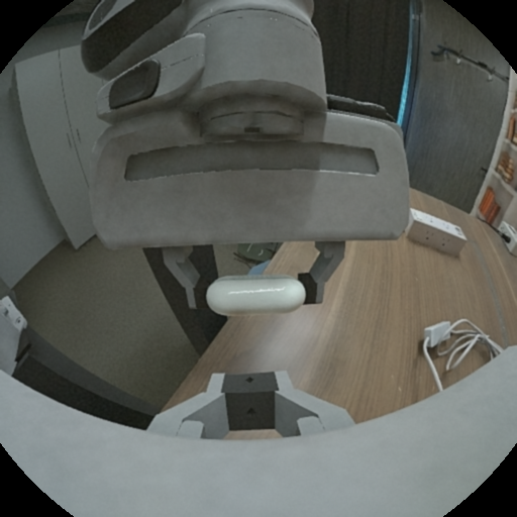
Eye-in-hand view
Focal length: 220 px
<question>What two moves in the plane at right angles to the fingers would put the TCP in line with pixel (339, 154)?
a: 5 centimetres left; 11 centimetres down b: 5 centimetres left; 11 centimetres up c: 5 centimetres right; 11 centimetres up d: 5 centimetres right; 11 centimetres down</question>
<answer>c</answer>
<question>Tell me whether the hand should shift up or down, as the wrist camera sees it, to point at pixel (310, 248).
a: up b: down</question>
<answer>a</answer>
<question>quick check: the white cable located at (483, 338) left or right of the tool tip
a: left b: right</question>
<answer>b</answer>
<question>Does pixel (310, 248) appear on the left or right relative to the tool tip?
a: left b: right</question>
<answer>b</answer>
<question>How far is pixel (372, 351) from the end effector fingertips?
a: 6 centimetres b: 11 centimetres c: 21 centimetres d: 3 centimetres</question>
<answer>c</answer>
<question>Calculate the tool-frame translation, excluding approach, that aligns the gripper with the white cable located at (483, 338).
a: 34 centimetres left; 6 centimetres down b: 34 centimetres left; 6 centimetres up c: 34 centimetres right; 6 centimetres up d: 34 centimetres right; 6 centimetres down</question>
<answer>d</answer>
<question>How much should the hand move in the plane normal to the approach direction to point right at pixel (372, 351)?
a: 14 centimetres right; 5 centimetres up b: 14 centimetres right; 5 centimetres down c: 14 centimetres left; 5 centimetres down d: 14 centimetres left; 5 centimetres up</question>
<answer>b</answer>
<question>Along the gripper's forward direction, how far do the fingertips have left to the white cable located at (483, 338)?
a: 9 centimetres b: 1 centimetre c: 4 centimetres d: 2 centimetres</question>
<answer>a</answer>
